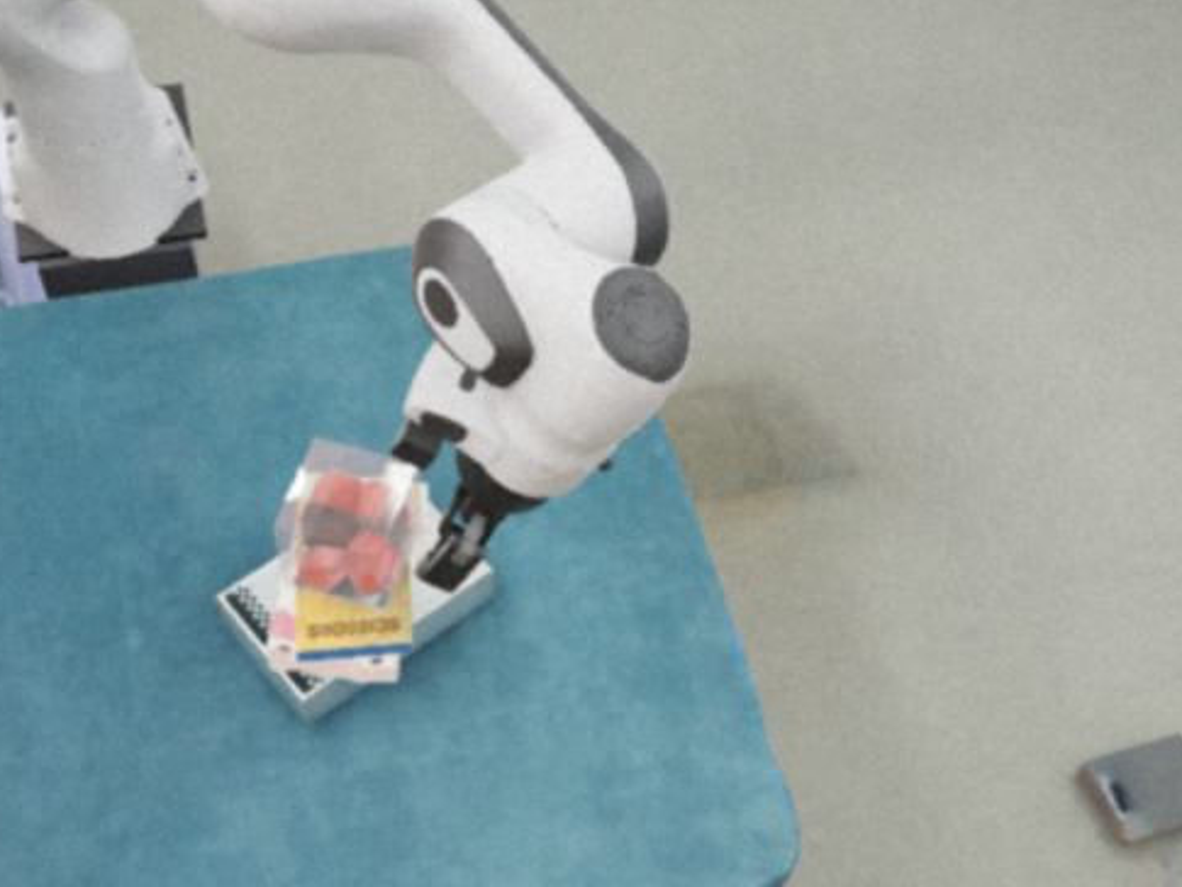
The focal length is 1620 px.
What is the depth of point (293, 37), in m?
0.980
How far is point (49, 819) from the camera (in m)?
1.251
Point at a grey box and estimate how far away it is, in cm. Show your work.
Location: (1141, 795)
Opposite edges: (1137, 746), (1164, 837)
Span in pixels = √((1164 - 1137)² + (837 - 746)²) = 95 px
Actual span ≈ 12.4 cm
Depth = focal length · actual span / span in pixels = 1620 · 12.4 / 95 = 211.5 cm
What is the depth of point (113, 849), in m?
1.246
